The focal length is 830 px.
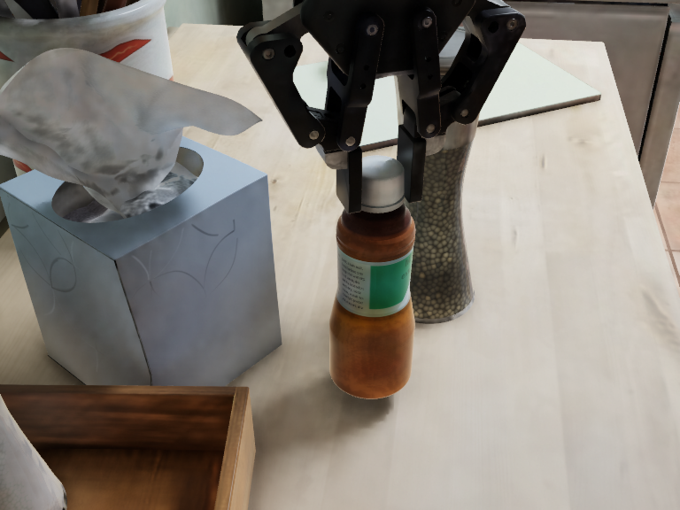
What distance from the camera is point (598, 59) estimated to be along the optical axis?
37.59 inches

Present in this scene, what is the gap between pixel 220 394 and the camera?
45.2cm

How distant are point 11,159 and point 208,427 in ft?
1.183

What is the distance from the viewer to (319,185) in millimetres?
733

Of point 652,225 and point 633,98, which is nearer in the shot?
point 652,225

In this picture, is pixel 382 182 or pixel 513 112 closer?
pixel 382 182

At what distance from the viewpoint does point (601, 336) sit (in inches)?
22.31

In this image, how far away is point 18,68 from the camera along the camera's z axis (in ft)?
1.931

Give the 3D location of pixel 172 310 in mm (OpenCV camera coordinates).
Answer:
(-94, 31, 464)

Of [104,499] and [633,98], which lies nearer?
[104,499]

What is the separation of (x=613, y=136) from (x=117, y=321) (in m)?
0.537

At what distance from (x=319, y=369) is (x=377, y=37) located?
245 millimetres

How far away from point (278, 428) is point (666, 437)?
23.1cm

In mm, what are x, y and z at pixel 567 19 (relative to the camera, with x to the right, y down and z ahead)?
(330, -341, 1202)

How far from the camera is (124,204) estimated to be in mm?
491

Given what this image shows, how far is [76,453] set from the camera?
1.562 ft

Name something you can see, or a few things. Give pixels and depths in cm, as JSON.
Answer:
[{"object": "brown bottle", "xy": [359, 335], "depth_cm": 47.3}]

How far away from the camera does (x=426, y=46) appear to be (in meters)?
0.381
